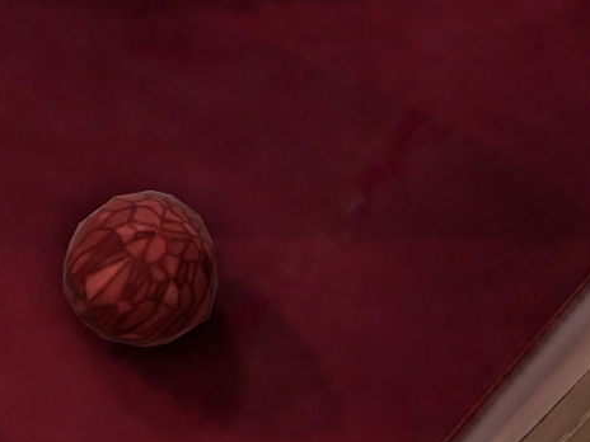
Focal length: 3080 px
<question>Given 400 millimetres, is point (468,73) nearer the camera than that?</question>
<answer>No.</answer>
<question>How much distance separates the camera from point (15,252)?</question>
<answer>506 millimetres.</answer>
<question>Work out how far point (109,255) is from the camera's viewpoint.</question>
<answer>492 millimetres.</answer>
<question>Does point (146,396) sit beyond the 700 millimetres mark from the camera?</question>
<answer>No.</answer>
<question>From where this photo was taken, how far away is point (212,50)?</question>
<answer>537 millimetres.</answer>
